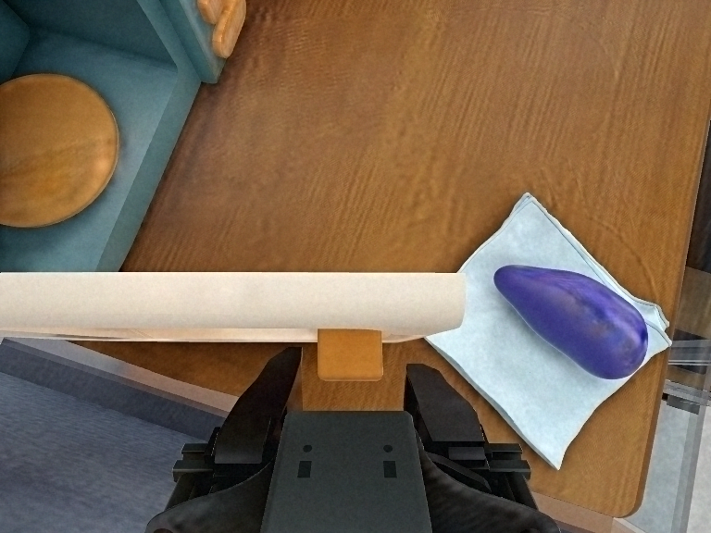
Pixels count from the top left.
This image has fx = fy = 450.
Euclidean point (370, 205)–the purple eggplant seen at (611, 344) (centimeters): 14.2
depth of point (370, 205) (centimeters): 26.4
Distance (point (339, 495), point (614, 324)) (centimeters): 16.9
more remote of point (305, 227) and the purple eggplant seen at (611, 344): point (305, 227)
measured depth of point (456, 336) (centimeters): 23.5
